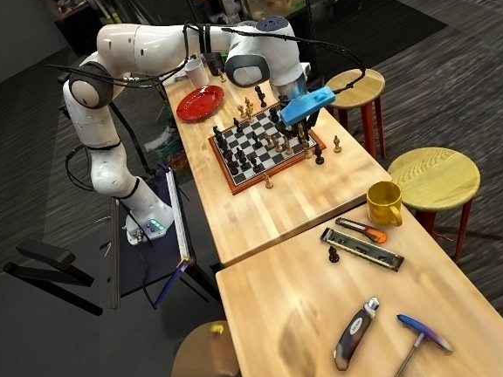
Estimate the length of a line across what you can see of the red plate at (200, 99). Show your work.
Actual span ≈ 25.4 cm
Edges: (177, 114), (223, 91)
Span in pixels = √((223 − 177)² + (114 − 91)²) = 51 px
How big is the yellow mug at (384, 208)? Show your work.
Actual span ≈ 12.5 cm
Edges: (383, 180), (385, 225)
Span in pixels = √((385 − 383)² + (225 − 180)²) = 45 px
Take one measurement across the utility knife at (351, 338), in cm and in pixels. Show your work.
Actual span ≈ 19.2 cm
Edges: (336, 366), (374, 296)
Span in pixels = √((374 − 336)² + (366 − 296)²) = 80 px
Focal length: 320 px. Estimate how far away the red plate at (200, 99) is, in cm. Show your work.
Depth = focal length × actual span ÷ span in pixels = 320 × 25.4 ÷ 51 = 159.4 cm
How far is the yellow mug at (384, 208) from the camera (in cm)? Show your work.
Depth = focal length × actual span ÷ span in pixels = 320 × 12.5 ÷ 45 = 88.9 cm
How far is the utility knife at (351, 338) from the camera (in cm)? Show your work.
Depth = focal length × actual span ÷ span in pixels = 320 × 19.2 ÷ 80 = 76.8 cm
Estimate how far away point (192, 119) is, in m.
1.512
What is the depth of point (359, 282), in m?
0.835
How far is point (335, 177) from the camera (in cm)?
106.0
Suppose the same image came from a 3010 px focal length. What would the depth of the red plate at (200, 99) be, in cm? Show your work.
Depth = focal length × actual span ÷ span in pixels = 3010 × 25.4 ÷ 51 = 1499.1 cm
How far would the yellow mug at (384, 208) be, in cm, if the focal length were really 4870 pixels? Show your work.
Depth = focal length × actual span ÷ span in pixels = 4870 × 12.5 ÷ 45 = 1352.8 cm
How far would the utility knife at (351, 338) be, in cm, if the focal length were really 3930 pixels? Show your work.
Depth = focal length × actual span ÷ span in pixels = 3930 × 19.2 ÷ 80 = 943.2 cm
